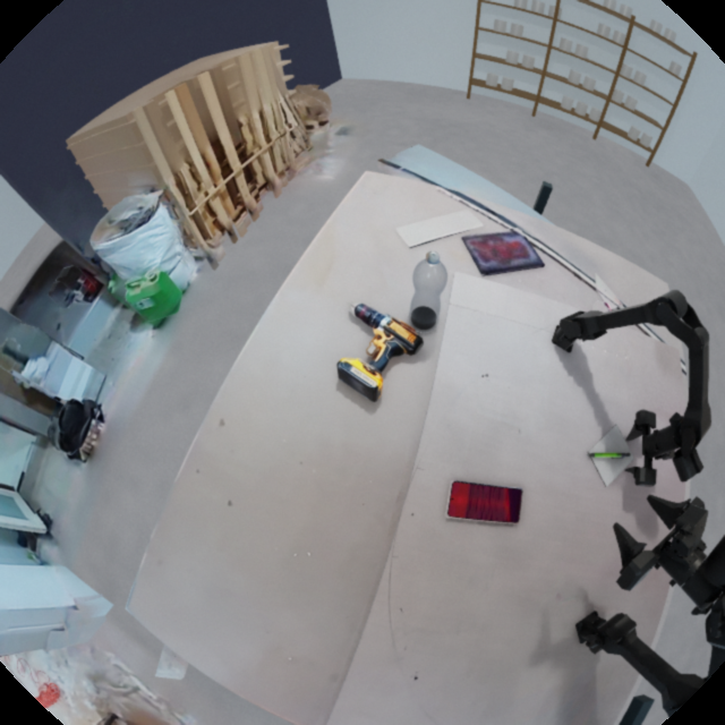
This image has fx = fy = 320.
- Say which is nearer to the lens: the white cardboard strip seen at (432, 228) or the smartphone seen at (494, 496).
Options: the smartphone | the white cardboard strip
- the smartphone
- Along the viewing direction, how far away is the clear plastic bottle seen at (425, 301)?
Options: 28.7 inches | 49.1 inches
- 28.7 inches
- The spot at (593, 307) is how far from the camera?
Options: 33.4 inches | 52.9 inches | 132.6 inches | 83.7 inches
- 33.4 inches
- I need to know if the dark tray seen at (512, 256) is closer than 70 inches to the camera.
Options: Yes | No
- Yes
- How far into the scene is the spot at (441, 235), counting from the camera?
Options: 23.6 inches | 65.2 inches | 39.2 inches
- 39.2 inches
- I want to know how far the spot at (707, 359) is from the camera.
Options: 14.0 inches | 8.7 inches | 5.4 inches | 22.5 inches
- 14.0 inches
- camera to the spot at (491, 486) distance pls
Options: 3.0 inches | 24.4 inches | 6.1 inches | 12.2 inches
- 24.4 inches
